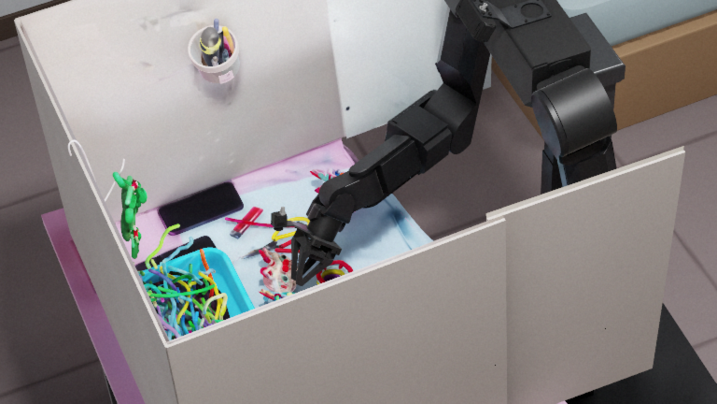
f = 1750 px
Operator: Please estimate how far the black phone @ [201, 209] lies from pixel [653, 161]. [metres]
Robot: About 1.12 m.
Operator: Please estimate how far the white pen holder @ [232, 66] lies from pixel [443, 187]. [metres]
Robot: About 1.42 m.
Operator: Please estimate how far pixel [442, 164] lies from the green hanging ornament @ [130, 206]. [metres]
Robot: About 1.78 m.
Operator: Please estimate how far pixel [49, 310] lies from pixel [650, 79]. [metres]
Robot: About 1.68 m.
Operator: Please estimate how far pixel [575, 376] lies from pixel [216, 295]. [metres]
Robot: About 0.69 m.
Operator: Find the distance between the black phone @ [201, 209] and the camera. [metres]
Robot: About 3.61 m.
